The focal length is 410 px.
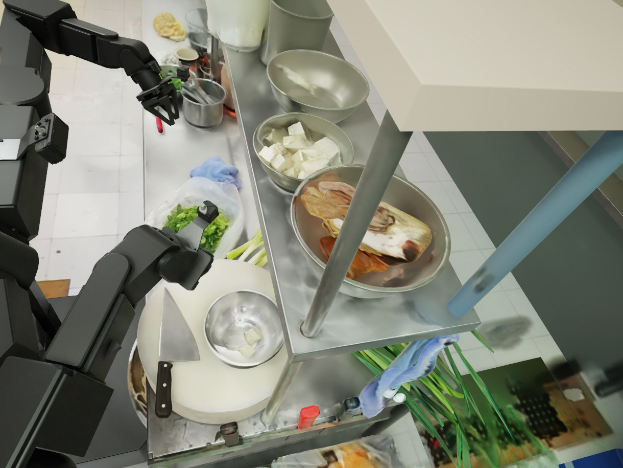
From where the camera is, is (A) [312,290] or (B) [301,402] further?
(B) [301,402]

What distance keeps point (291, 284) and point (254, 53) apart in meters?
0.64

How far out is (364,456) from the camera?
1.18 metres

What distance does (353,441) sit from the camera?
1140 mm

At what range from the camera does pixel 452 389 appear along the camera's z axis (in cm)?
104.1

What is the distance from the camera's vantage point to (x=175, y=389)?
831 mm

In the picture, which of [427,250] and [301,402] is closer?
[427,250]

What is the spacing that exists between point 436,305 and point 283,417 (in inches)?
19.66

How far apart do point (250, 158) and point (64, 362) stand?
0.44m

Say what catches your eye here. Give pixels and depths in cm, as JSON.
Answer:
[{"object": "steel knife", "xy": [184, 349], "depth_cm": 87.9}, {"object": "steel bowl", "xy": [307, 88], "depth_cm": 93.6}]

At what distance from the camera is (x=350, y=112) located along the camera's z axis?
2.727 ft

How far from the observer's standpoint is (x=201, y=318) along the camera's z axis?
3.069 ft

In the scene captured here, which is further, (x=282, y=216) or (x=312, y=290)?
(x=282, y=216)

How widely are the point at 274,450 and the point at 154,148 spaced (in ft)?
3.71

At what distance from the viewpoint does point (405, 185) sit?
2.176 ft

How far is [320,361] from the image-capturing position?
104.5cm

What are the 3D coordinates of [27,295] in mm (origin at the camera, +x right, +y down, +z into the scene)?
(-422, 92, 613)

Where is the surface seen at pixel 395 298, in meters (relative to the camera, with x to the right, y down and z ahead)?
(0.129, 0.099, 0.639)
